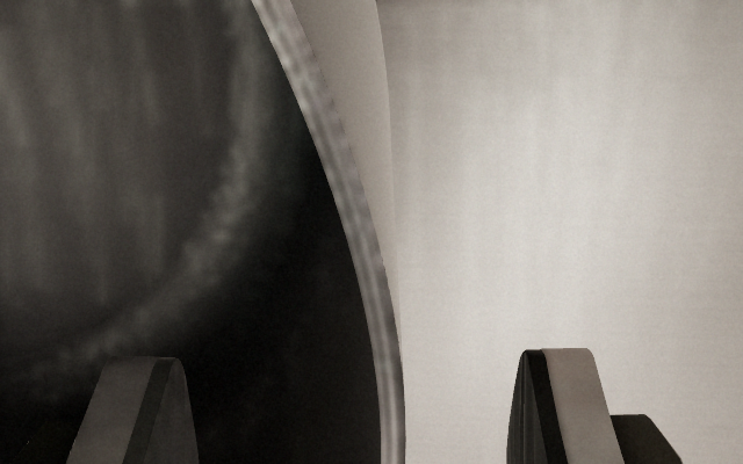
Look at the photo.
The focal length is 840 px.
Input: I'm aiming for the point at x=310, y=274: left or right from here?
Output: Left
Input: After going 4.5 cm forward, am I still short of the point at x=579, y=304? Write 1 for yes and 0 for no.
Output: 1
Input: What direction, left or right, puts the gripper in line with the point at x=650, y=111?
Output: Right
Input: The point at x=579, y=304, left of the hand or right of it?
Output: Right
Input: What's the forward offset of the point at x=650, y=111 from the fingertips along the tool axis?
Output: 9.3 cm
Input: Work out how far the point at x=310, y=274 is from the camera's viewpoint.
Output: 17.7 cm
